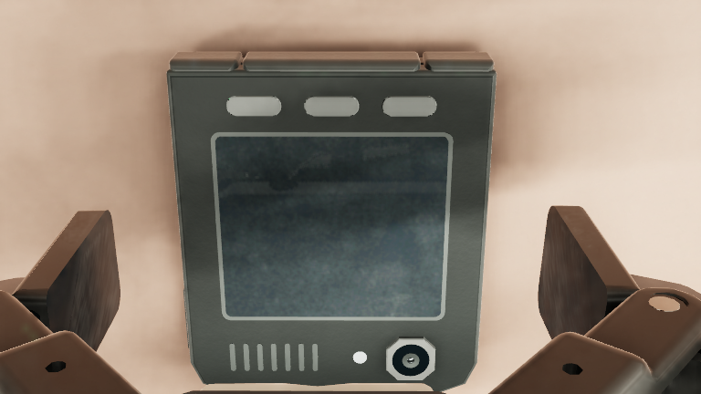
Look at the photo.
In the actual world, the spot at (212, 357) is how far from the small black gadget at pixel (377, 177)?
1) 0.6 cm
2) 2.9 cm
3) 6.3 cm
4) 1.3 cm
3)
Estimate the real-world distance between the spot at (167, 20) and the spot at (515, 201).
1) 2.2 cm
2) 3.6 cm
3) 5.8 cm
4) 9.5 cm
4)
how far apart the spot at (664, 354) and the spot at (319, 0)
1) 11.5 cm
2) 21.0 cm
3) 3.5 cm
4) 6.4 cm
1)
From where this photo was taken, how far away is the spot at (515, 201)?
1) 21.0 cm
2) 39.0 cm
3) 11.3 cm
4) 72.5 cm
1)
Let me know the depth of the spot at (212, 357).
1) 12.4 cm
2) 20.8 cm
2)
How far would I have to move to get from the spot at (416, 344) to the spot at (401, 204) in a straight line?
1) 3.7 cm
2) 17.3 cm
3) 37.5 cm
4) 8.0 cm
1)
